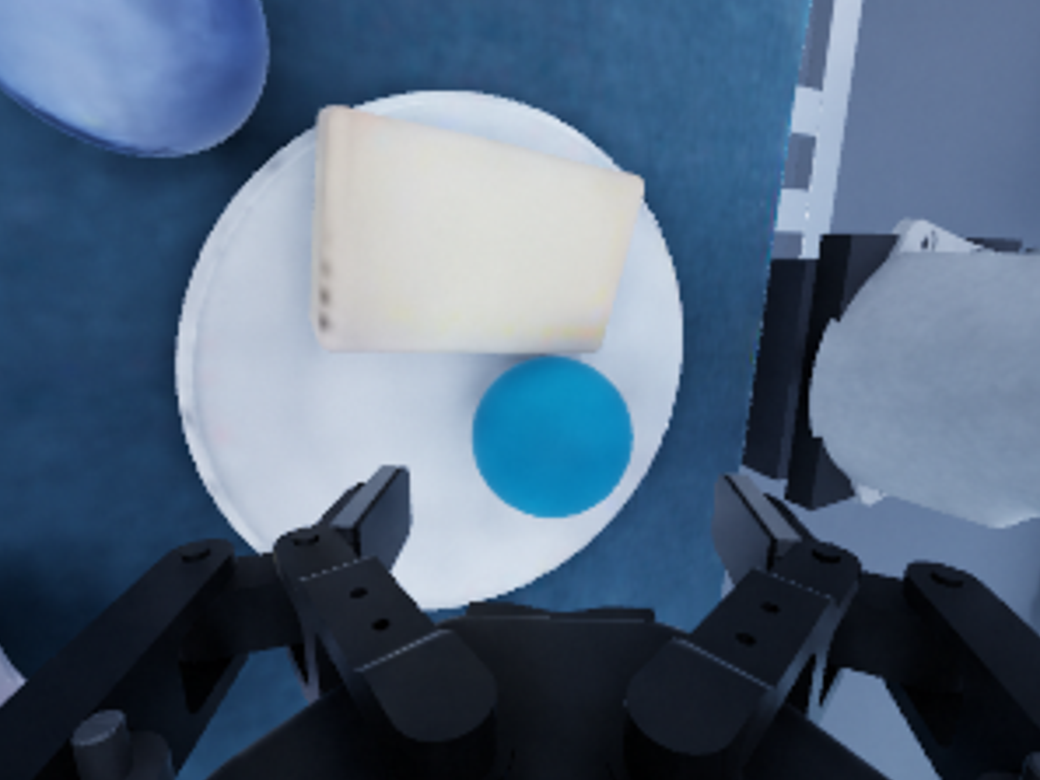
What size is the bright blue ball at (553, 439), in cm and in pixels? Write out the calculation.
Actual size ≈ 5.7 cm
Edges: (553, 357), (553, 517)
Size in pixels = 517 - 357 = 160 px
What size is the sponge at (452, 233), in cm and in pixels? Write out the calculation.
Actual size ≈ 10.6 cm
Edges: (311, 228), (630, 240)
Size in pixels = sqrt((630 - 311)^2 + (240 - 228)^2) = 319 px
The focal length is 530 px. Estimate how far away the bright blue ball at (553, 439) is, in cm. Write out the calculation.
Depth = focal length * actual size / size in pixels = 530 * 5.7 / 160 = 18.9 cm
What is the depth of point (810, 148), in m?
1.042
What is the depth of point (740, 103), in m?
0.257
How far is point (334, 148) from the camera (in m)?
0.138
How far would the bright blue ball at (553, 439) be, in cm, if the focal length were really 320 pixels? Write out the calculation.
Depth = focal length * actual size / size in pixels = 320 * 5.7 / 160 = 11.4 cm
